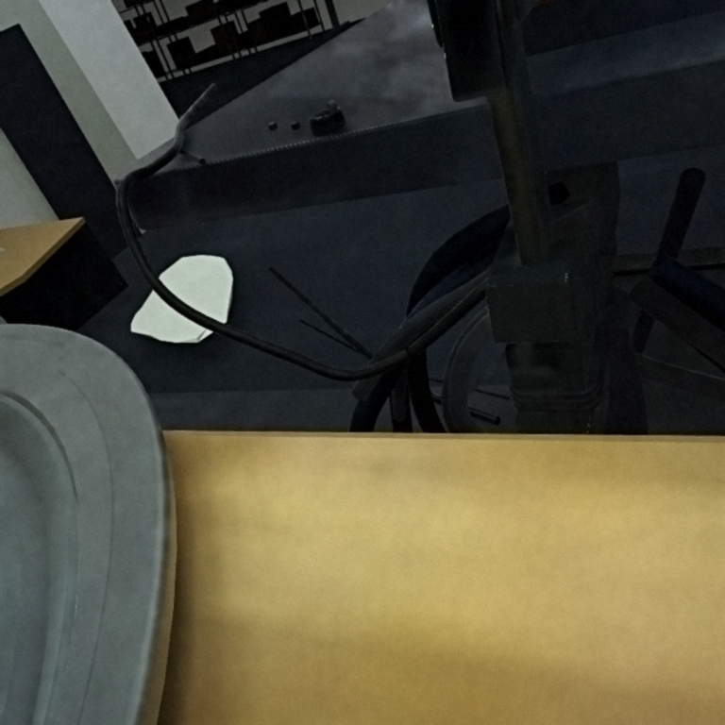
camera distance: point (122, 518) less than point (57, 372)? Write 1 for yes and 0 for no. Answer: 1
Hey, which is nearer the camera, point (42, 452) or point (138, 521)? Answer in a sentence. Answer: That would be point (138, 521).
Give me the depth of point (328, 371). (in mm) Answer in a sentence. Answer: I'd estimate 167 mm.
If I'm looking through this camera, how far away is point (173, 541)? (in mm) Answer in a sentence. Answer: I'd say 98 mm.
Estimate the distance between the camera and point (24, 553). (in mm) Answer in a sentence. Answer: I'd say 120 mm.
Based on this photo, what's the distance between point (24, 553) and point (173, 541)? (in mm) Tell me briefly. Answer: Roughly 42 mm in a straight line.
